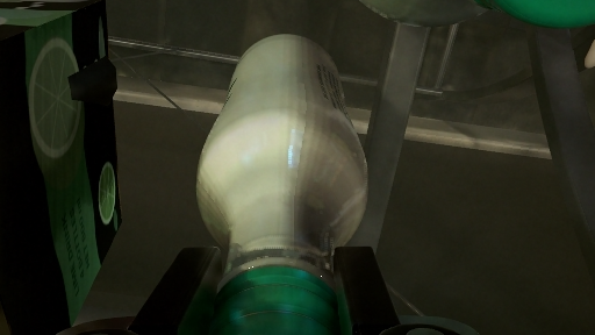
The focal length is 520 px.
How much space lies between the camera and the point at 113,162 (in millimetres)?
243

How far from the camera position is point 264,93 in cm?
14.6

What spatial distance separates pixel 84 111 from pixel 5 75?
59 mm

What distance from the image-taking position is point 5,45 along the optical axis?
0.464ft

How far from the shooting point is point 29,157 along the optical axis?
0.518 ft

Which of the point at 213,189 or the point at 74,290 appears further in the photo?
the point at 74,290

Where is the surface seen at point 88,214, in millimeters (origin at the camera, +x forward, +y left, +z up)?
(211, 84, -19)

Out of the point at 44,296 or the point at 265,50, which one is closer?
the point at 44,296

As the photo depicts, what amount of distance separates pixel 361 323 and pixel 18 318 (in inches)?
4.91

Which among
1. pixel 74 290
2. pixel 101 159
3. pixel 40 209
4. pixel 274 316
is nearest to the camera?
pixel 274 316

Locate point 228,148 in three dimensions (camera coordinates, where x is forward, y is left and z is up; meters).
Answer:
(0.130, 0.017, 0.005)

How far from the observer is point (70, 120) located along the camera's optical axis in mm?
188

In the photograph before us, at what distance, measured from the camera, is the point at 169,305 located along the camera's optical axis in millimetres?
74

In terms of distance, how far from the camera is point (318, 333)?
3.22 inches

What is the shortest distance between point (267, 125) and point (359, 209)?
0.03 m

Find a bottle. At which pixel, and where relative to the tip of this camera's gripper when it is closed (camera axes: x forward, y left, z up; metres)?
[262,207], offset (0.010, 0.004, 0.018)

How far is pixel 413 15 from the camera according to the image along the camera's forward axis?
117 mm

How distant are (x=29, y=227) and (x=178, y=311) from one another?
10.9cm
